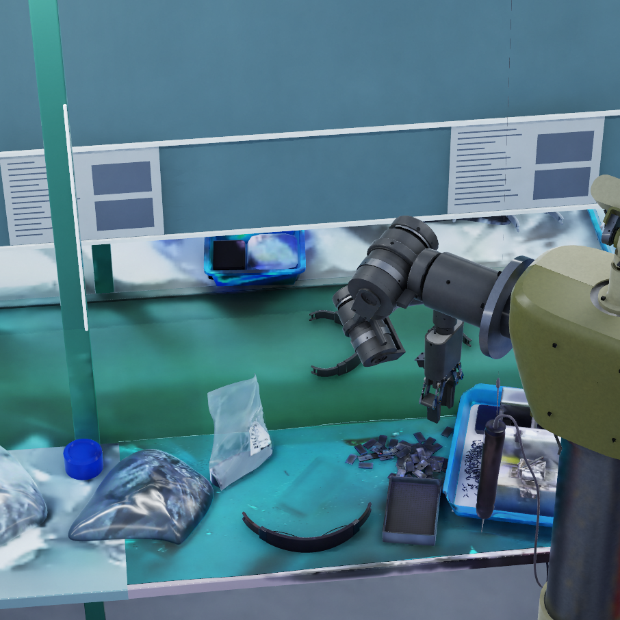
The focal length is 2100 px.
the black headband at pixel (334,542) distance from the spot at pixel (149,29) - 99 centimeters.
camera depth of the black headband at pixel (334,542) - 387 centimeters.
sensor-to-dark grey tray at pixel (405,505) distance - 393 centimeters.
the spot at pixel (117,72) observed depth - 382 centimeters.
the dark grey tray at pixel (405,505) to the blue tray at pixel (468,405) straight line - 31 centimeters.
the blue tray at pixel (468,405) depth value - 415 centimeters.
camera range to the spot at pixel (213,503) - 397 centimeters.
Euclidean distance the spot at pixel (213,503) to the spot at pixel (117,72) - 83 centimeters.
